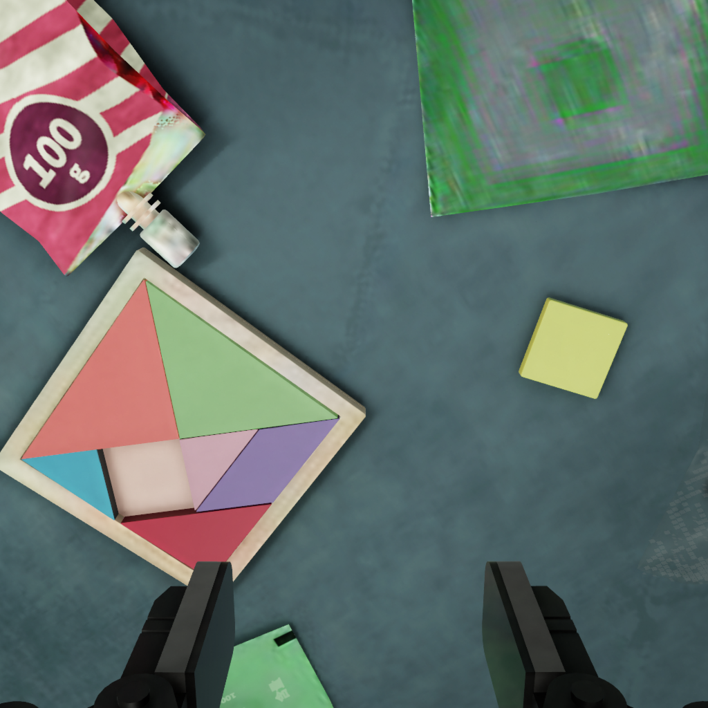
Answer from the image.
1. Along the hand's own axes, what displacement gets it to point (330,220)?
left by 0.4 inches, up by 2.4 inches, forward by 7.2 inches
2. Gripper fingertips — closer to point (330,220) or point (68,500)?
point (330,220)
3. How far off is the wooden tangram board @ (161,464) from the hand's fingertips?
around 8.1 inches
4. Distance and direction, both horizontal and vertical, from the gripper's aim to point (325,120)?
left by 0.5 inches, up by 3.9 inches
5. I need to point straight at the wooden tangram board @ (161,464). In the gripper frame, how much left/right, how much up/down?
left by 3.5 inches, down by 1.9 inches
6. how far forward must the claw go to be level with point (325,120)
around 7.2 inches
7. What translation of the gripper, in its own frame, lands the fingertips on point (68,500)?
left by 5.1 inches, down by 2.5 inches, forward by 6.8 inches
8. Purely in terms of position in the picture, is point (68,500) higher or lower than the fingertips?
higher
